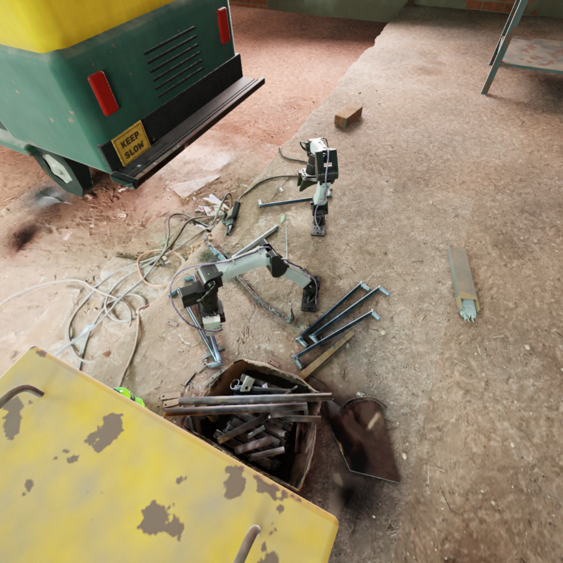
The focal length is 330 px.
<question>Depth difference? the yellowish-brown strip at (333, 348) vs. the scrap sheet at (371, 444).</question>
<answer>0.7 feet</answer>
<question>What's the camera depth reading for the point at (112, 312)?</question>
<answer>5.5 feet</answer>
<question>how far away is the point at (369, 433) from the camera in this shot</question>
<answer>3.8 feet</answer>
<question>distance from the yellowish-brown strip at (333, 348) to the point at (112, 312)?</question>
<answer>3.7 feet</answer>
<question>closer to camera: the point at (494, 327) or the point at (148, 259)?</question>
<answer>the point at (494, 327)</answer>
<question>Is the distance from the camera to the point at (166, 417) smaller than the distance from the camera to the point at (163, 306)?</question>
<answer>yes</answer>
